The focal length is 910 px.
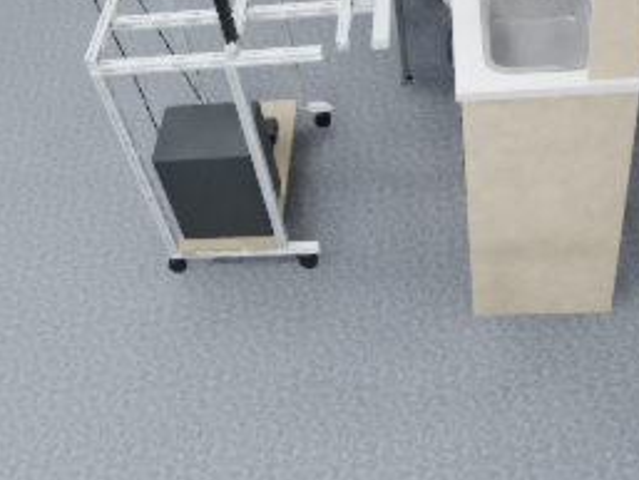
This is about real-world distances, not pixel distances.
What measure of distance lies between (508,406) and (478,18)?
742mm

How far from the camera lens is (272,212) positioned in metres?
1.91

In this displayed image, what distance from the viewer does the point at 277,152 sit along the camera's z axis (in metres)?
2.16

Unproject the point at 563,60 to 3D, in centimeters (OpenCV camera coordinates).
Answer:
(40.9, -30.0, 150.6)

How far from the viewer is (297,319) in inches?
77.62

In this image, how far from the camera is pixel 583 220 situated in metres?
1.64

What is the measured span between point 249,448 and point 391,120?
35.73 inches

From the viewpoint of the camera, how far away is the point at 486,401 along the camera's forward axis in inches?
70.45

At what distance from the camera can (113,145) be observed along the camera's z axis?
2.39 meters

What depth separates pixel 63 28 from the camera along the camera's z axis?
9.024 feet

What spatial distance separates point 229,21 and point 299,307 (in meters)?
0.70

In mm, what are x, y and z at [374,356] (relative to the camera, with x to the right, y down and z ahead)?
(112, 234, 1887)

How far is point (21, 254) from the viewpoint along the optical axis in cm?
220.7

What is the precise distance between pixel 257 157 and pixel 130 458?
24.93 inches

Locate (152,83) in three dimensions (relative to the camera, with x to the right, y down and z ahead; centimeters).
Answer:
(-46.4, -43.7, 252.6)

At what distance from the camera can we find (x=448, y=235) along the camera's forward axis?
6.711 feet

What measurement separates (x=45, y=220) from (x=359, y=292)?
0.82 meters

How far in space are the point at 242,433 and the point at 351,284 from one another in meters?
0.40
